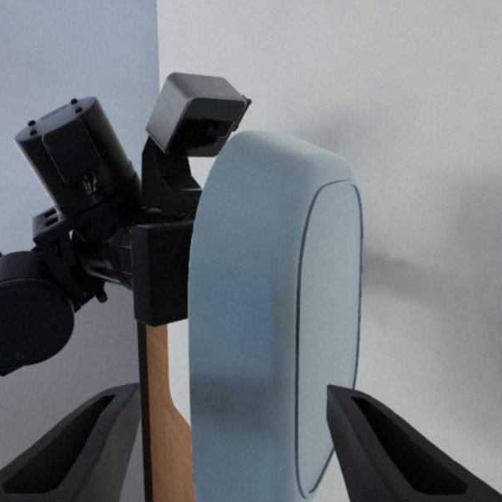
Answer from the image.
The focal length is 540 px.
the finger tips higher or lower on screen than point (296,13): Lower.
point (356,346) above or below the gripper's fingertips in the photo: Above.
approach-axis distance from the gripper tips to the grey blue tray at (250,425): 1 cm.
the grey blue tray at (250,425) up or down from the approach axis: Down.
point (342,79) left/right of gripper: Right.
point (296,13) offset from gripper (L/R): Right: 5 cm.
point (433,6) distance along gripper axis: 18 cm.
